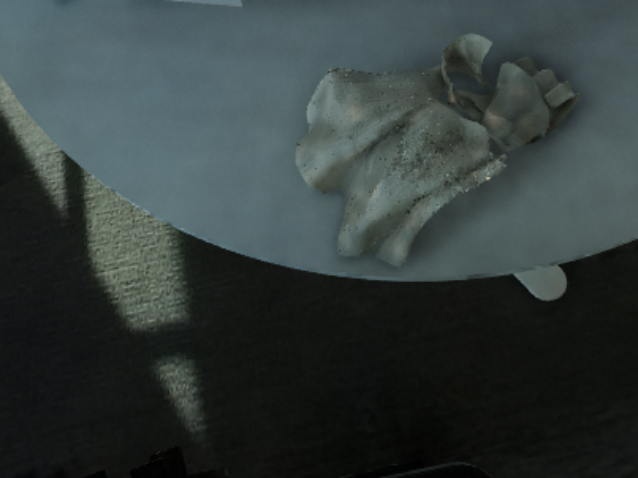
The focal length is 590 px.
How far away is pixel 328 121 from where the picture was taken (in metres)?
0.50

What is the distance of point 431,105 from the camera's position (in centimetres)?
44.4

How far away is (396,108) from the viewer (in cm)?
45.6

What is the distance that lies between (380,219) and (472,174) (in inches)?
3.02

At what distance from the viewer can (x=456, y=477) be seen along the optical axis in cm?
30.7

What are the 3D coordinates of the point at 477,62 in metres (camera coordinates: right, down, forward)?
(0.132, -0.146, 0.477)

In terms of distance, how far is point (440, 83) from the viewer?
488mm

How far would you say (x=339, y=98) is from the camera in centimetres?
48.0

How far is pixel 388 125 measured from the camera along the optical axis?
45.2 cm

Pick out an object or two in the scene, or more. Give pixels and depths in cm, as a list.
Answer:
- crumpled beige-grey towel [383,144]: 45.9 cm

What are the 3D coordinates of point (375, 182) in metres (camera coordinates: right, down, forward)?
(0.046, -0.045, 0.467)

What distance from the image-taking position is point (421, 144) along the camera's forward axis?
16.91 inches

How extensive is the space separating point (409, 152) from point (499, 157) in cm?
7.3
